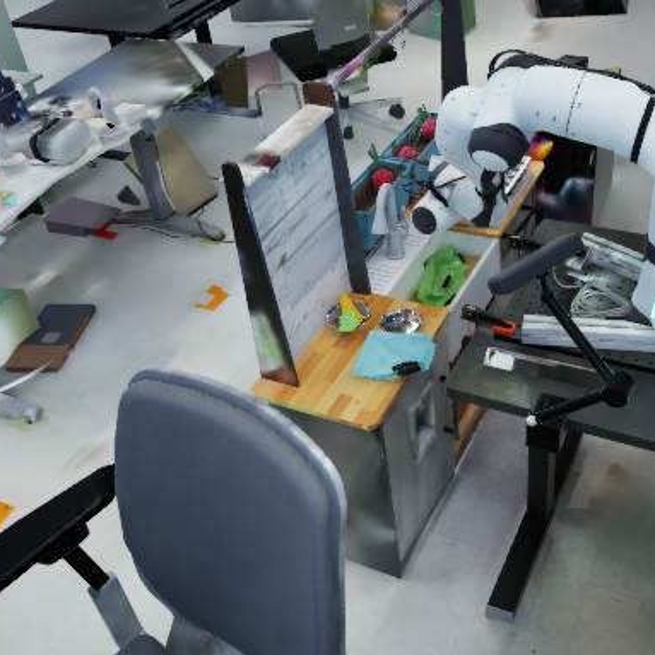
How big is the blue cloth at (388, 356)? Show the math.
Actual span ≈ 15.6 cm
Edges: (359, 354), (432, 359)
Apparent span = √((432 − 359)² + (359 − 354)²) = 73 px
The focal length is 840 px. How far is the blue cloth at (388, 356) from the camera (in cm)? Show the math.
Depth = focal length × actual span / apparent span = 840 × 15.6 / 73 = 179.5 cm
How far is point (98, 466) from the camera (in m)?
2.419
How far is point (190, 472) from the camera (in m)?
1.146
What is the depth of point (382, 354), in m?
1.784
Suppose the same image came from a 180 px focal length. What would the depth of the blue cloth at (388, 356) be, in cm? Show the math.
Depth = focal length × actual span / apparent span = 180 × 15.6 / 73 = 38.5 cm
